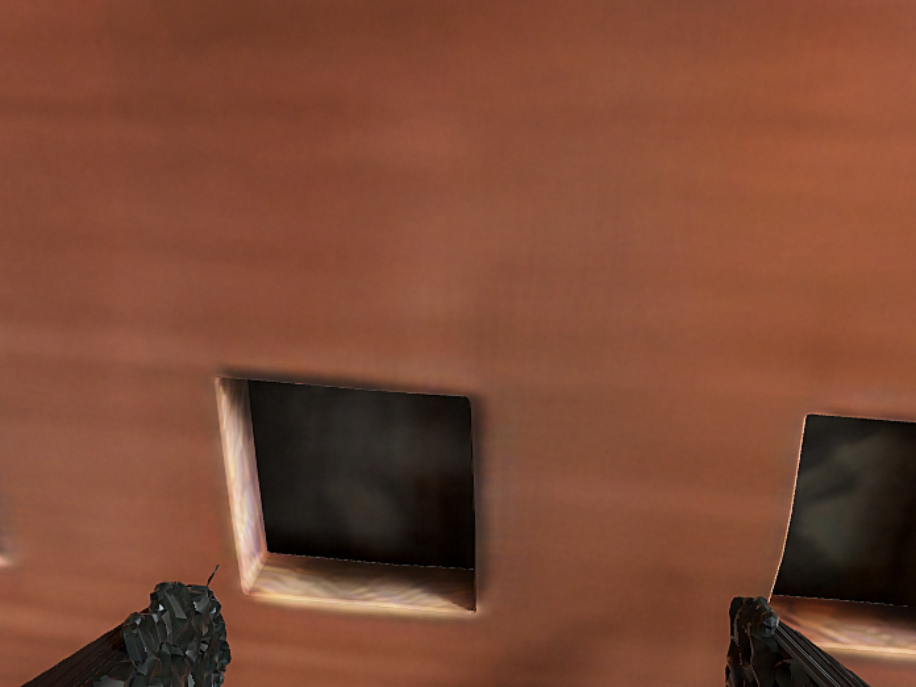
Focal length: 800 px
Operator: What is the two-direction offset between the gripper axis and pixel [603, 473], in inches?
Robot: Right: 0.6 in, up: 0.7 in
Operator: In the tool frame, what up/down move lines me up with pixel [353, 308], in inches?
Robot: Up: 1.5 in
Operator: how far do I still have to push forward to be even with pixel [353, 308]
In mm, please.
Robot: Approx. 13 mm
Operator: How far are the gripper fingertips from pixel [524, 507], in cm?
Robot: Approx. 1.7 cm
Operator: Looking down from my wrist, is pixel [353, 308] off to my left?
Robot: Yes
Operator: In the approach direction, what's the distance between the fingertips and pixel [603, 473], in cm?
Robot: Approx. 1.0 cm
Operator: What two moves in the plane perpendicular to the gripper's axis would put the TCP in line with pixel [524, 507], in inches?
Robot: Right: 0.3 in, up: 0.4 in
